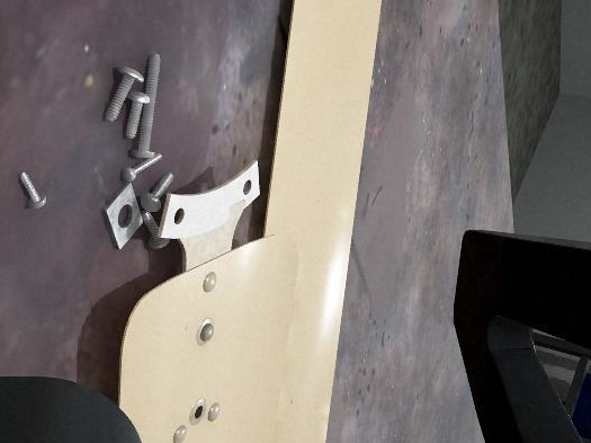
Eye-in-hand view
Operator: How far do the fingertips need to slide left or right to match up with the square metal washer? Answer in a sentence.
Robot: It comes to 19 millimetres left.
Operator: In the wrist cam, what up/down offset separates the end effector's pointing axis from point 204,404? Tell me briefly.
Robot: About 190 millimetres down.
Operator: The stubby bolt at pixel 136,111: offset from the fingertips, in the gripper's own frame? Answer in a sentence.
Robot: Go 13 millimetres left, 47 millimetres down and 231 millimetres forward.
